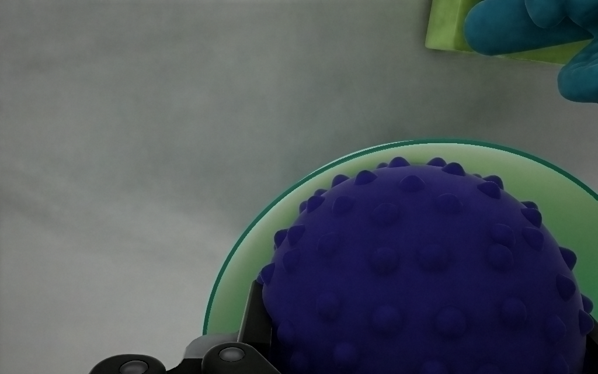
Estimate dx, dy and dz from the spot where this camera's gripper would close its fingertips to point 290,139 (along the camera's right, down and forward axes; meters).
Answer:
(-0.034, -0.055, 0.086)

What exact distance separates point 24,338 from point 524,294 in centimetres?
25.6

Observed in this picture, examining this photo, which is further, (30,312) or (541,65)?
(30,312)

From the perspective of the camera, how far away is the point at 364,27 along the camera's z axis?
24.1cm

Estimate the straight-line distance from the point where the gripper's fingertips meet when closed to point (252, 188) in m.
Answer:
0.111

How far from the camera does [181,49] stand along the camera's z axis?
0.803 ft

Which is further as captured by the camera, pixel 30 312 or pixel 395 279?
pixel 30 312

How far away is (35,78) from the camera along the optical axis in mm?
249

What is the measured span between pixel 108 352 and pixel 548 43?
0.799 ft

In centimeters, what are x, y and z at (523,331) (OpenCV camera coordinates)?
(4.5, 2.9, 11.2)

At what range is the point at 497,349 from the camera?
0.361ft

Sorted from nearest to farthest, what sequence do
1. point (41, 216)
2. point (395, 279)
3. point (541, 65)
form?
point (395, 279) < point (541, 65) < point (41, 216)

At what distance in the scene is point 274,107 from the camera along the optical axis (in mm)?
250

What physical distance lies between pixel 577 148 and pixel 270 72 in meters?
0.141

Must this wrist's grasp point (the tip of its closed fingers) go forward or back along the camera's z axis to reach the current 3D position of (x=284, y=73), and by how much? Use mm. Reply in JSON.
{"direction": "forward", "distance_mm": 79}

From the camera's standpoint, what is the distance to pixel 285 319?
126 mm

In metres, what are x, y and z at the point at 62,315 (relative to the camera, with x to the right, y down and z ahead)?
(-0.118, 0.064, 0.280)

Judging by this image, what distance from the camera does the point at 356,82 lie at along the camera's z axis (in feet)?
0.809

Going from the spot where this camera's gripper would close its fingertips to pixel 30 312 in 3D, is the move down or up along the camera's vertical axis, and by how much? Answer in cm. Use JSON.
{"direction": "down", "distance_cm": 2.8}

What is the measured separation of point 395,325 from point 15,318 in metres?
0.237

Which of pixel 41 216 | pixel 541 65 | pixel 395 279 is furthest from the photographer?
pixel 41 216

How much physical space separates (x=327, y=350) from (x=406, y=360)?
0.65 inches

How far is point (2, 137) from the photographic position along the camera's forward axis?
0.257 metres

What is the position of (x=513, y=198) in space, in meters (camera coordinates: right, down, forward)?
(0.052, 0.003, 0.136)

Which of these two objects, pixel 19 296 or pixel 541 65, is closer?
pixel 541 65

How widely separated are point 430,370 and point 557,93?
0.181m

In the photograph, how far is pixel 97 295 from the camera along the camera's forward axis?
277 millimetres
